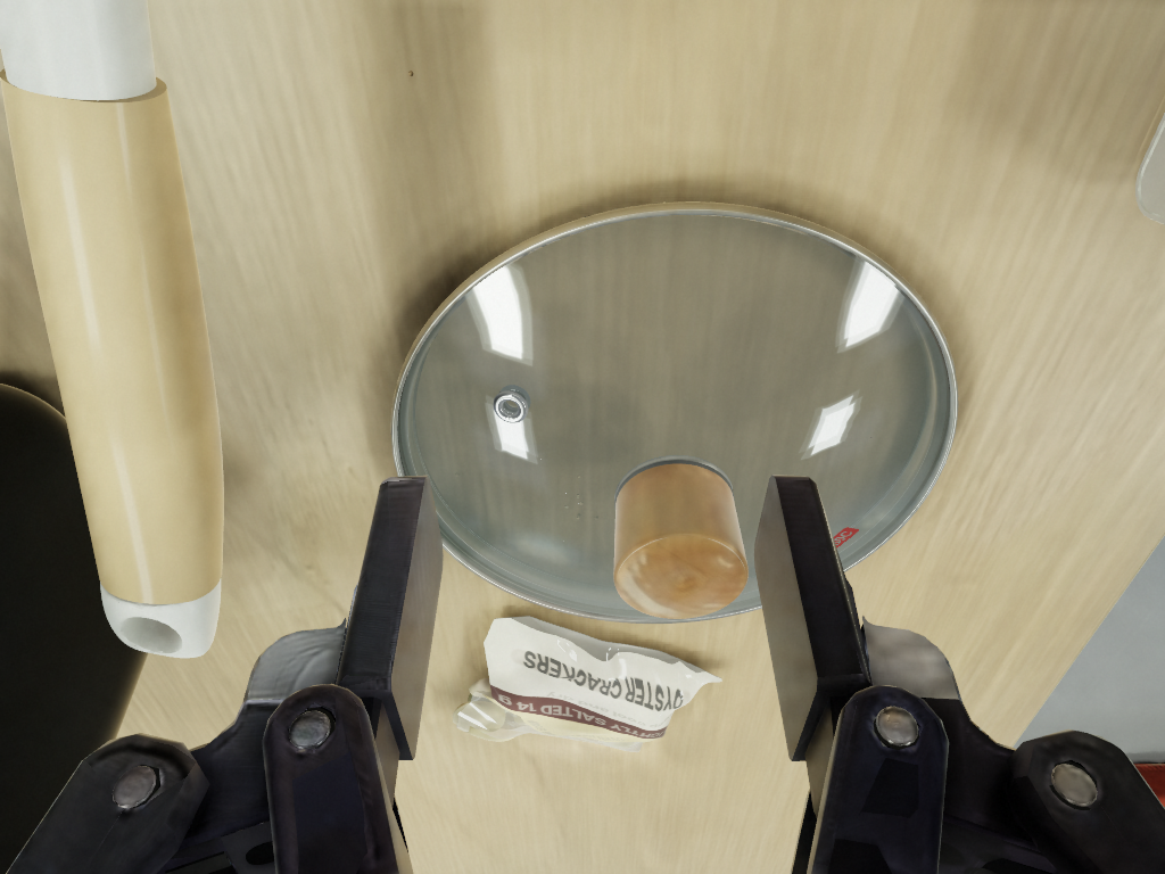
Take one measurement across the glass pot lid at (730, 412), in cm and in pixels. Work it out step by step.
Actual size ≈ 16.3 cm
Edges: (391, 412), (957, 412)
Size in pixels = 957 − 391 = 566 px
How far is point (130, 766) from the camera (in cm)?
9.4
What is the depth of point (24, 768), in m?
0.211
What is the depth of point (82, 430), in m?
0.149
